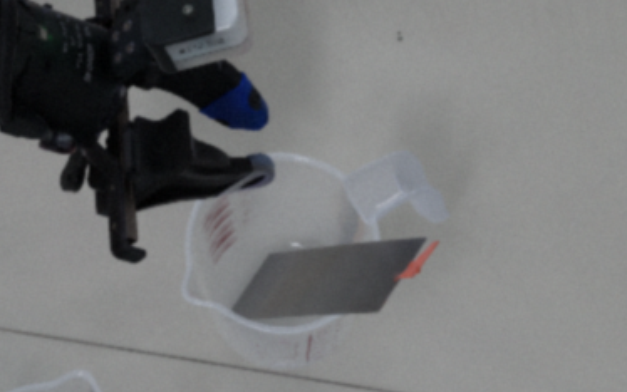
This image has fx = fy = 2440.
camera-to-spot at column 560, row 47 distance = 1.30 metres
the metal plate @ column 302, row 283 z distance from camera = 1.19 metres
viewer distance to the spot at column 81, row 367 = 1.23 metres
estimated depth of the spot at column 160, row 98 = 1.29 metres
